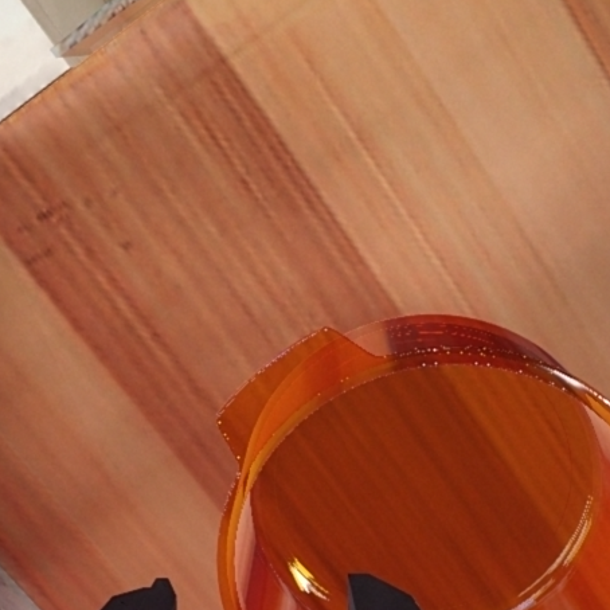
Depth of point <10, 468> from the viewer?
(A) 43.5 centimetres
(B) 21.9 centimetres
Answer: B
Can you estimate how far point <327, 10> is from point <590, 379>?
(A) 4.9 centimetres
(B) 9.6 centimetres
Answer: B
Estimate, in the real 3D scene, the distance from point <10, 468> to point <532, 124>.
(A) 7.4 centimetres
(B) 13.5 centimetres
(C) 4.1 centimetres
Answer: B
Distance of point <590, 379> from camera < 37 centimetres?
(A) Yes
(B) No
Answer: A
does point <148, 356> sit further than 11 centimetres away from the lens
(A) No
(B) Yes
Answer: B
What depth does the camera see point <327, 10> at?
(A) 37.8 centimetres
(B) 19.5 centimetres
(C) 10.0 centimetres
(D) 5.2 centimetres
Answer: B
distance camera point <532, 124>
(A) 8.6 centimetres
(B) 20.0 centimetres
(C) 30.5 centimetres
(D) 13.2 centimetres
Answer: B
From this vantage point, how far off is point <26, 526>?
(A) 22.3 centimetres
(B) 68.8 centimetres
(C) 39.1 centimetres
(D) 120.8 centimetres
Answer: A
